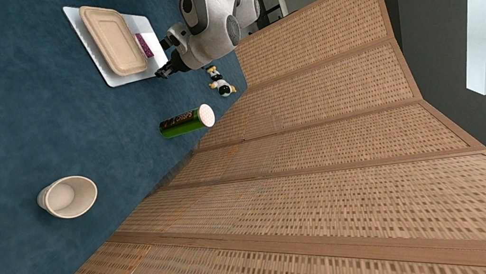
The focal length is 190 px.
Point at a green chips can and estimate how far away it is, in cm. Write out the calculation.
Pixel: (183, 122)
Edge pixels: (177, 115), (183, 133)
Size in pixels = √((183 - 177)² + (133 - 115)²) = 19 px
Real size ≈ 6.9 cm
Depth = focal length × real size / size in pixels = 190 × 6.9 / 19 = 69.0 cm
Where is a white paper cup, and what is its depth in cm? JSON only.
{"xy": [62, 198], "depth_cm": 41.9}
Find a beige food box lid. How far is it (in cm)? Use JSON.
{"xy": [124, 52], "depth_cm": 58.7}
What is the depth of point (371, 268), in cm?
37.1
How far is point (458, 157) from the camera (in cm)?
65.1
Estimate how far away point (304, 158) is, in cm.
102.3
